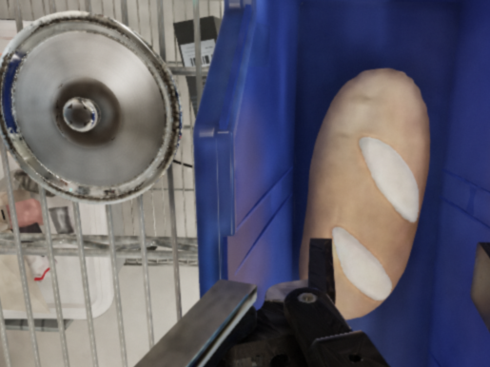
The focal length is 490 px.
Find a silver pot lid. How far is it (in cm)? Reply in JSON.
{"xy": [60, 86], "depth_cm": 24.8}
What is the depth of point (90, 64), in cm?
24.5
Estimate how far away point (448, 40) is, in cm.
26.5
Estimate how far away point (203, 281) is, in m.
0.165
